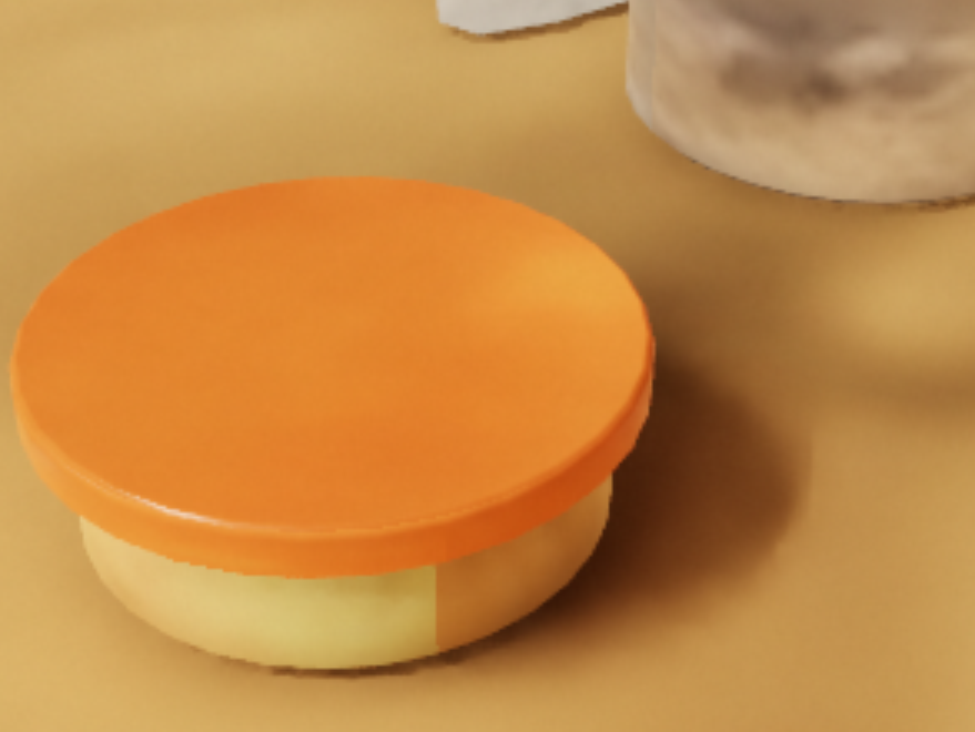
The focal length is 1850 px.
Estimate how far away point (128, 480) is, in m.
0.204
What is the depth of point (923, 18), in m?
0.296
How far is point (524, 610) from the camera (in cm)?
22.7
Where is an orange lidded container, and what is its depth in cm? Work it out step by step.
Pixel: (261, 370)
Endpoints: (16, 422), (645, 422)
Apparent size = 645 - 16 = 629 px
True size: about 7.2 cm
Depth = focal length * true size / apparent size = 1850 * 7.2 / 629 = 21.2 cm
